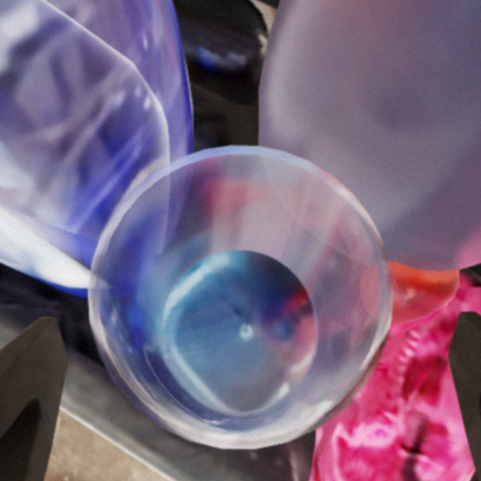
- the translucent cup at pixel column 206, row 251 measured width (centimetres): 7
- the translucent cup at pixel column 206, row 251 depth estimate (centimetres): 18
